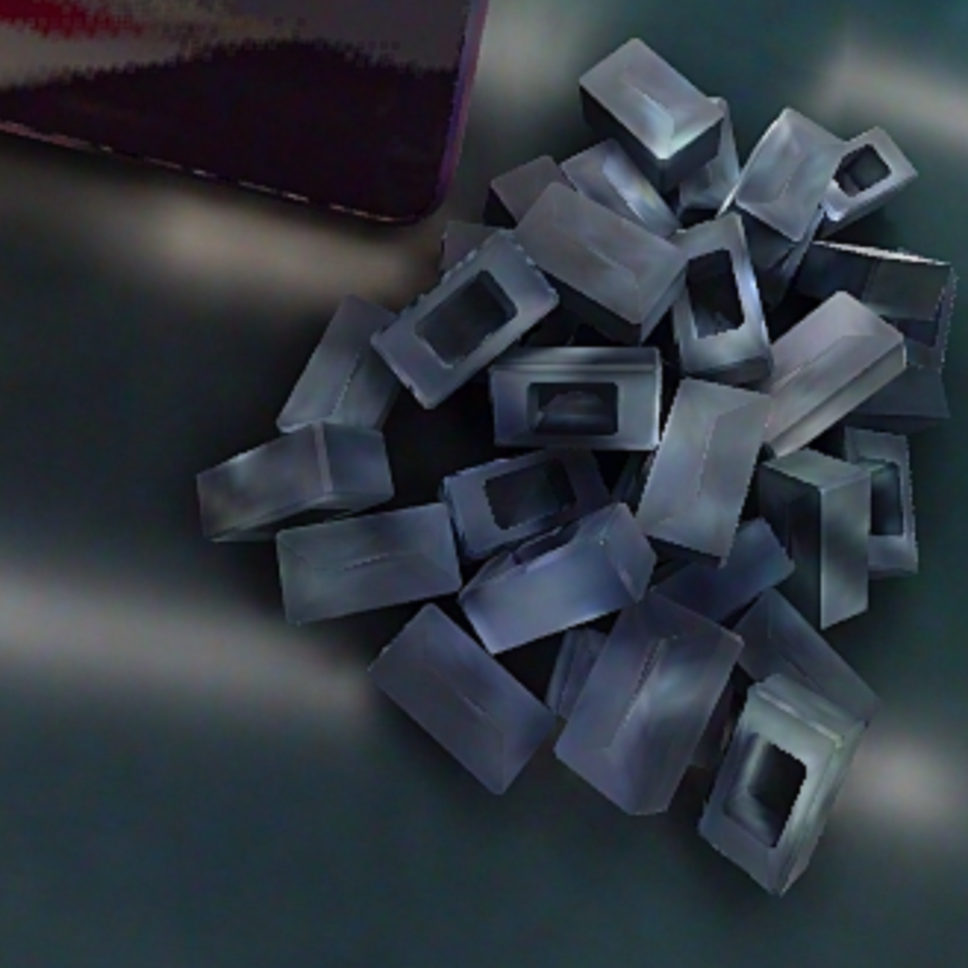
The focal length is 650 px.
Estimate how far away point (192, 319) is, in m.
0.09
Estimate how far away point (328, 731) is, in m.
0.08
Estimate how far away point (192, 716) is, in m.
0.07
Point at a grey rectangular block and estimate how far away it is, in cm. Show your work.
Pixel: (781, 757)
Edges: (738, 867), (814, 691)
Size in the image = √((814 − 738)² + (867 − 691)²) = 192 px
True size ≈ 2.1 cm
Depth = focal length × true size ÷ size in the image = 650 × 2.1 ÷ 192 = 7.1 cm
